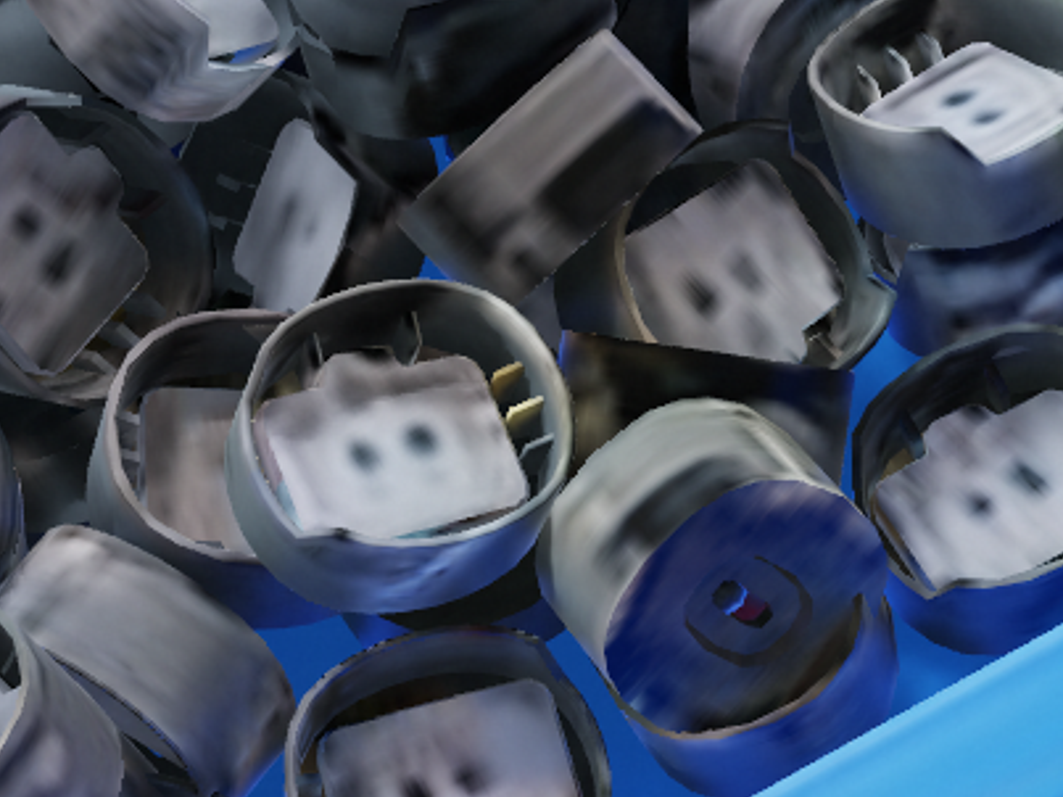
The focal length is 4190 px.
the round housing at pixel (x=428, y=386) depth: 0.362 m.
the round housing at pixel (x=428, y=386) aperture needed: 0.030 m.
